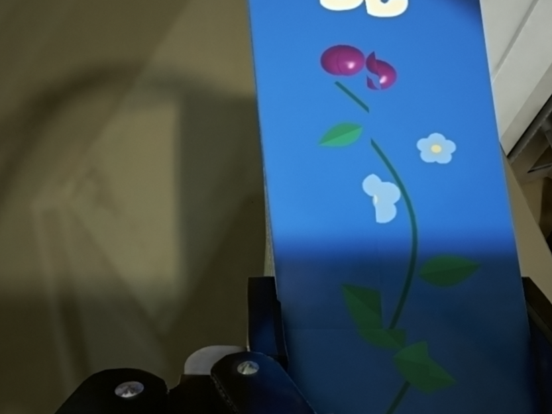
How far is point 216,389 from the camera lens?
0.118 metres

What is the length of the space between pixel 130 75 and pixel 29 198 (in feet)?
0.276

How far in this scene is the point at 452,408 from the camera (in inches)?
5.53

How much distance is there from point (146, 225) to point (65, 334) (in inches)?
2.52

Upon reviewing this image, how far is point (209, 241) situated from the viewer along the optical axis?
0.367m

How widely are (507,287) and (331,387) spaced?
4.0cm

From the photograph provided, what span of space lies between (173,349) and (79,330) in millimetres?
45

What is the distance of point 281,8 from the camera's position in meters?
0.182

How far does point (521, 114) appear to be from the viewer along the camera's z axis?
104.3 centimetres

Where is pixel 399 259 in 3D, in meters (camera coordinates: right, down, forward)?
(0.025, 0.011, 0.153)

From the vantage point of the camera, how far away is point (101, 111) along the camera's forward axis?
1.283 feet

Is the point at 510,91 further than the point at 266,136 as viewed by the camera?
Yes

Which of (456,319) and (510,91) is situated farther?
(510,91)

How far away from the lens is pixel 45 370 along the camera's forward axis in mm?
345

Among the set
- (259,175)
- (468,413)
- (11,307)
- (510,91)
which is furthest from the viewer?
(510,91)

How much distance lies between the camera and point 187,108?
0.392m

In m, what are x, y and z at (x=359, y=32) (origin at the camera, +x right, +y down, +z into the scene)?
(0.020, -0.041, 0.178)

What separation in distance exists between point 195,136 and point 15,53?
0.364ft

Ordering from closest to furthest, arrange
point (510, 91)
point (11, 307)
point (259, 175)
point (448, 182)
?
point (448, 182) → point (11, 307) → point (259, 175) → point (510, 91)

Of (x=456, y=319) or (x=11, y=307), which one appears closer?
(x=456, y=319)

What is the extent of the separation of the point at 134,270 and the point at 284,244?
0.218 meters

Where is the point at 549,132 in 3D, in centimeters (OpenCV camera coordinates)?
(39.6, -10.7, 109.9)

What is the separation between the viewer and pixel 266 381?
11.7cm
